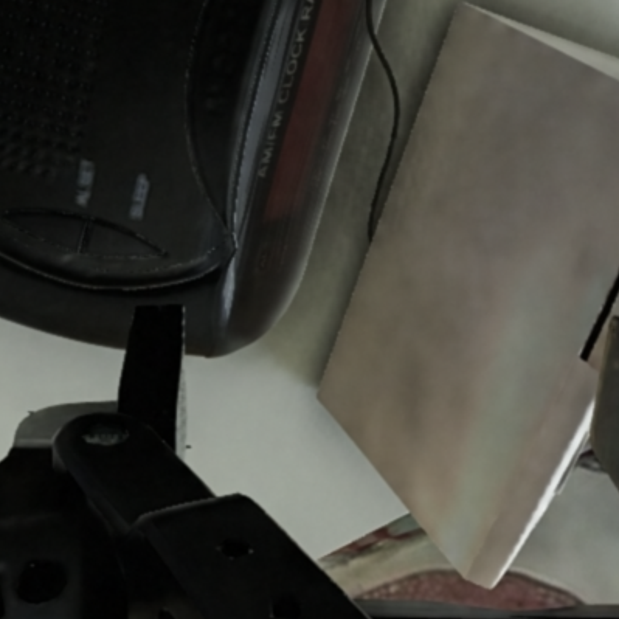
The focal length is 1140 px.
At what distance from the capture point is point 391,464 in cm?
26.7

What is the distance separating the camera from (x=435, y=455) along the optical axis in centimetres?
25.4

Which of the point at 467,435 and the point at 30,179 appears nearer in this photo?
the point at 30,179

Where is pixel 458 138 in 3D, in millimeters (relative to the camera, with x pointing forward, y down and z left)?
(256, -37, -32)

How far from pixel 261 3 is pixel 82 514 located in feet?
0.382

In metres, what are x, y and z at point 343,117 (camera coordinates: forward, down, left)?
(0.249, -0.041, -0.007)

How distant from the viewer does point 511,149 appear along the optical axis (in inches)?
9.57

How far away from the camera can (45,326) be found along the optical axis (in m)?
0.231

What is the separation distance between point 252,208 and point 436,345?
0.056 meters

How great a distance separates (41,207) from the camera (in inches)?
8.30

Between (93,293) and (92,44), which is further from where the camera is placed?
(93,293)

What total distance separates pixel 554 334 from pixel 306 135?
0.063 m

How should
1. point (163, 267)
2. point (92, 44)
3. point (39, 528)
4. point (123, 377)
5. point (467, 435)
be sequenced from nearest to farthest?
point (39, 528) < point (123, 377) < point (92, 44) < point (163, 267) < point (467, 435)

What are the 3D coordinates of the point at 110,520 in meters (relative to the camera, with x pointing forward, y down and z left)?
(0.106, 0.020, 0.019)

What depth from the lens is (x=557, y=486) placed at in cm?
25.7

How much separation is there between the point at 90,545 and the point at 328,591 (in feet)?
0.122

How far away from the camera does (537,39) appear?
0.789 feet

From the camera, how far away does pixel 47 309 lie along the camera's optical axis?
8.92 inches

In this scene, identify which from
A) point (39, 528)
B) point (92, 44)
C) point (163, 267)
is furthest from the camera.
point (163, 267)

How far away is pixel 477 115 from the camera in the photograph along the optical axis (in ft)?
0.827

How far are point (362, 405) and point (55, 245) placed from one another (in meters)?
0.094

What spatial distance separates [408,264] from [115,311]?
0.073m

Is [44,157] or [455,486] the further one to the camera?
[455,486]
